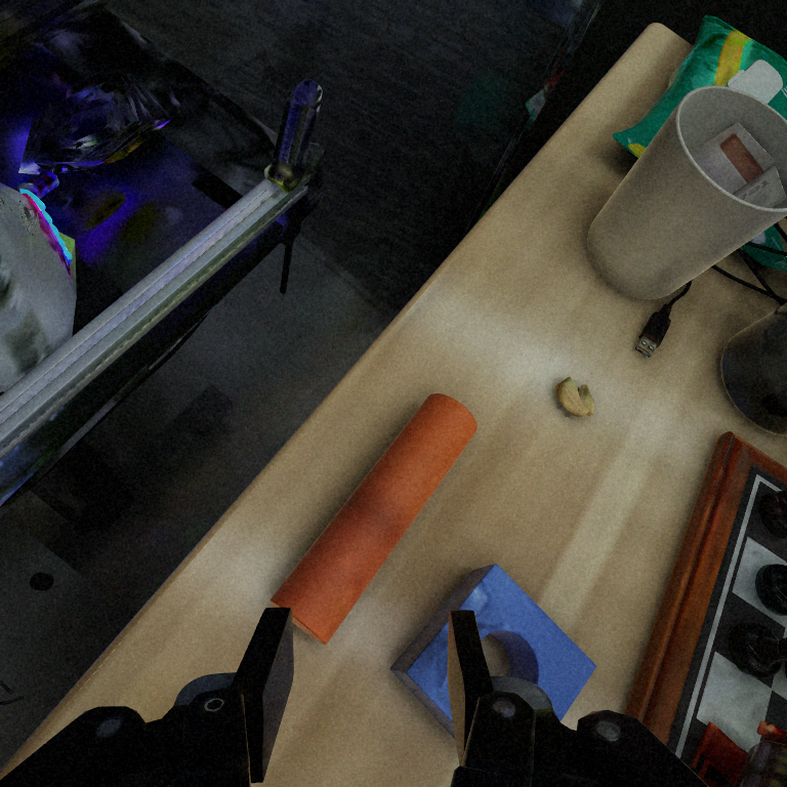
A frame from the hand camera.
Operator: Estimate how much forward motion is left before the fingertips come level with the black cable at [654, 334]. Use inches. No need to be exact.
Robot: About 12 inches, forward only.
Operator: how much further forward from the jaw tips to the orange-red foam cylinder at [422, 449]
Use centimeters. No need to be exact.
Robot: 18 centimeters ahead.
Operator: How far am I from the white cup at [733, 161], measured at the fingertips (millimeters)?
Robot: Distance is 426 millimeters.
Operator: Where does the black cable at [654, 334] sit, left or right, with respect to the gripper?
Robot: I'm going with right.
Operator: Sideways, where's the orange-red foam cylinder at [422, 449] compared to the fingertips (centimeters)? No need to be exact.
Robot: My estimate is 2 centimeters right.
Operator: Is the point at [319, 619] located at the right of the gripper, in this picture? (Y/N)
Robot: N
